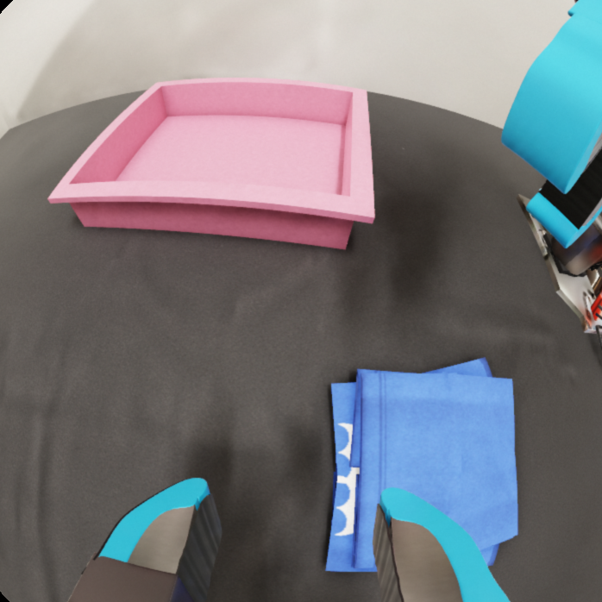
(1) What's the depth of the surface at (x=558, y=383) in this frame?
Solution: 10.6 inches
(2) To center the gripper on the surface at (x=285, y=296), go left or right?
Solution: left
(3) In this wrist-cam shot, is the surface at (x=438, y=365) on the left or the right side of the fingers?
Solution: right
(4) need the TCP aimed at the surface at (x=285, y=296), camera frame up or down?
Solution: up
(5) does the gripper need to shift left to line up with the surface at (x=558, y=383)
Return a boolean.
Solution: false
